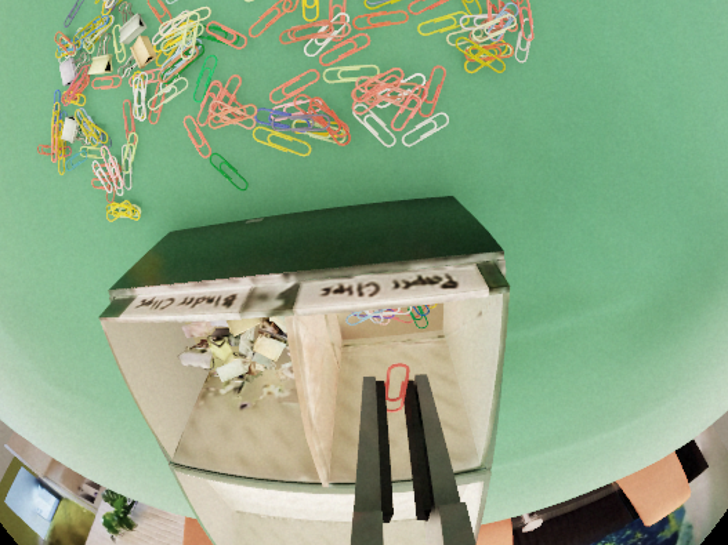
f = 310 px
Q: At what distance from the camera does the spot at pixel (x=373, y=293) appear in metres? Roughly is fine.
A: 0.10 meters.
Q: The spot at pixel (x=520, y=61) to the spot at pixel (x=384, y=418), how far in metres? Roughly is fine.
A: 0.17 meters.
Q: Does the camera see the spot at pixel (x=199, y=513) at a greater distance than the spot at pixel (x=384, y=418)? Write 1 for yes and 0 for no.
A: 1
Q: distance between the spot at pixel (x=180, y=424) and the spot at pixel (x=373, y=293) in metres? Roughly is fine.
A: 0.15 meters.
Q: I want the one farther from the camera, the spot at pixel (x=520, y=61) or the spot at pixel (x=194, y=414).
A: The spot at pixel (x=194, y=414).
Q: How far would I have to move to get from the spot at pixel (x=194, y=414) to the spot at pixel (x=199, y=513) in a straight line in metres? Roughly is fine.
A: 0.07 meters.
Q: Give the depth of the spot at pixel (x=180, y=424) relative to the camera. Use metres. Roughly is fine.
A: 0.15 meters.
